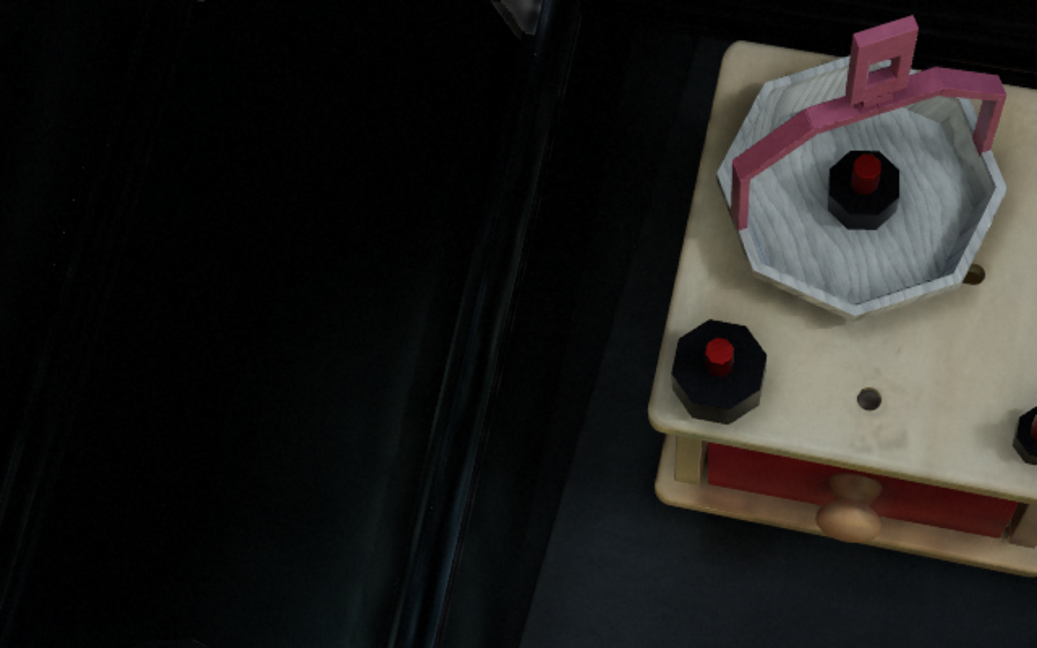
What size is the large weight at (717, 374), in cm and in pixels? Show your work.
Actual span ≈ 3.4 cm
Edge pixels: (709, 420), (727, 322)
Apparent span = √((727 - 709)² + (420 - 322)²) = 100 px
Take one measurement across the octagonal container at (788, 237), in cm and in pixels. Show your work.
Actual span ≈ 9.2 cm
Edge pixels: (752, 105), (989, 223)
Apparent span = √((989 - 752)² + (223 - 105)²) = 265 px
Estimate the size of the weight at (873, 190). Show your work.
Actual span ≈ 2.4 cm
Edge pixels: (828, 190), (899, 190)
Apparent span = 899 - 828 = 71 px
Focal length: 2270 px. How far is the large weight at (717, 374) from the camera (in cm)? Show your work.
Distance from the camera = focal length · actual span / apparent span = 2270 · 3.4 / 100 = 77.2 cm
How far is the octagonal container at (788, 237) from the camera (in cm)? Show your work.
Distance from the camera = focal length · actual span / apparent span = 2270 · 9.2 / 265 = 78.8 cm
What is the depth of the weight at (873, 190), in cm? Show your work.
Distance from the camera = focal length · actual span / apparent span = 2270 · 2.4 / 71 = 76.7 cm
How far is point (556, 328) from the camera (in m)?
0.910
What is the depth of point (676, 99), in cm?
93.9
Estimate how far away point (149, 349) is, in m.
0.920
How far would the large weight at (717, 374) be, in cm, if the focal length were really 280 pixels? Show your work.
Distance from the camera = focal length · actual span / apparent span = 280 · 3.4 / 100 = 9.5 cm
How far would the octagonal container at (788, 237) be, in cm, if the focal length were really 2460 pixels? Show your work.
Distance from the camera = focal length · actual span / apparent span = 2460 · 9.2 / 265 = 85.4 cm
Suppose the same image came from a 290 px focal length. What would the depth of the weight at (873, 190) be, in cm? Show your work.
Distance from the camera = focal length · actual span / apparent span = 290 · 2.4 / 71 = 9.8 cm
